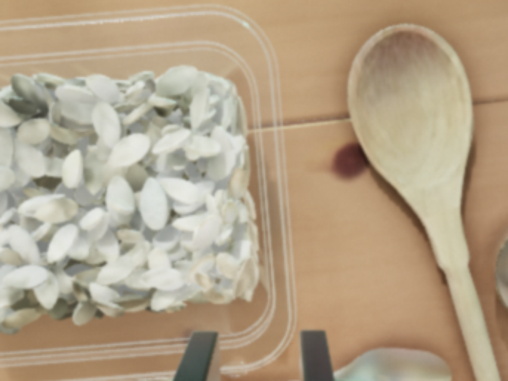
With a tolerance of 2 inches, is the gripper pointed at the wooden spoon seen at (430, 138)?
no
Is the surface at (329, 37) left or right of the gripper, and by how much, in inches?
right 1.1
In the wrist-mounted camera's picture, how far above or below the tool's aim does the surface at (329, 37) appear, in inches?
up 3.6
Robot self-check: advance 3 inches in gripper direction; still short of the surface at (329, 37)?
yes
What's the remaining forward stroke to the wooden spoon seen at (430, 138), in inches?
6.1
